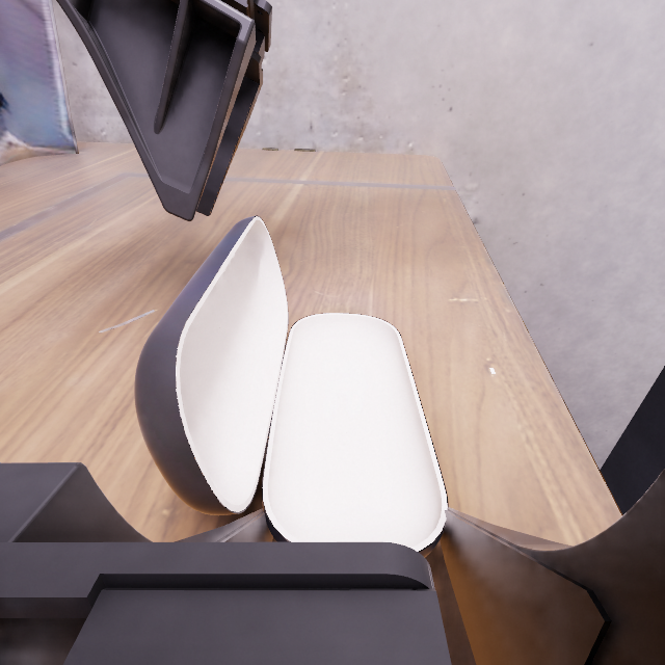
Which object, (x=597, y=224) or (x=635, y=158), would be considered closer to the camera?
(x=635, y=158)

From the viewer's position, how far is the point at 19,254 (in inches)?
14.52

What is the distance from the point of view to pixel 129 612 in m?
0.034

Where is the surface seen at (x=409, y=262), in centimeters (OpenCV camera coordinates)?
(7.0, -6.3, 36.8)

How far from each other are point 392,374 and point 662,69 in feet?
2.645

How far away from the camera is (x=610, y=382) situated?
1007 millimetres

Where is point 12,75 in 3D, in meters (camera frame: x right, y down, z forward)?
(-0.485, -0.390, 0.617)

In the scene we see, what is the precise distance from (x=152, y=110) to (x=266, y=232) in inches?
3.28

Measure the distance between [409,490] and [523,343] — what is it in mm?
152

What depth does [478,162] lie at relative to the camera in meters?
0.765

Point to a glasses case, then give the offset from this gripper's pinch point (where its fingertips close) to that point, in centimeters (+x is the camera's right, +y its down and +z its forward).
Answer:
[356, 411], offset (0.5, -2.8, 5.6)

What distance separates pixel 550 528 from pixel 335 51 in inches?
30.42

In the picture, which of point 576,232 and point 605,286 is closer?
point 576,232

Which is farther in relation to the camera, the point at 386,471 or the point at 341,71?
the point at 341,71

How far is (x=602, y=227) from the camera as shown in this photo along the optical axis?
0.807 meters

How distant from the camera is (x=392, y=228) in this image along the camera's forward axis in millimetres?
438

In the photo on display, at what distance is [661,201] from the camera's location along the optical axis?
2.531 ft

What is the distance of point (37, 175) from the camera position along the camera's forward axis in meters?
0.593
